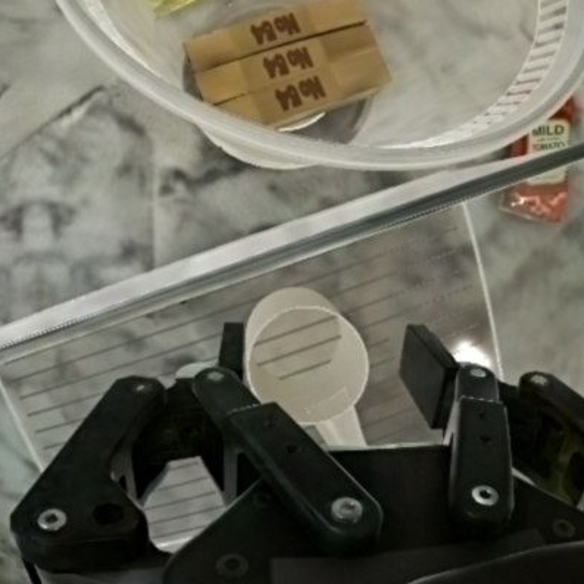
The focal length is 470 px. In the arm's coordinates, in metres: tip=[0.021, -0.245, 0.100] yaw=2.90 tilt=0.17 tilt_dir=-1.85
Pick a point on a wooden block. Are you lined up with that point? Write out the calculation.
Wooden block: at (246, 74)
Where the gripper would land: (306, 319)
Offset right in the picture ≈ -0.028 m
Offset up in the picture ≈ 0.102 m
Picture right, in the arm's axes = (cos(yaw), sin(yaw)) = (cos(2.90), sin(2.90)) = (-0.971, 0.239)
Picture up, in the arm's axes = (-sin(yaw), cos(yaw)) = (-0.239, -0.971)
Move = offset right · picture right + offset up · picture up = -0.028 · (-0.971, 0.239) + 0.102 · (-0.239, -0.971) = (0.003, -0.106) m
Target = tip + move = (0.021, -0.245) + (0.003, -0.106) = (0.024, -0.351) m
Distance to move = √(0.003² + (-0.106)²) = 0.106 m
Lined up (within 0.02 m)? 0.106 ≥ 0.02, so no
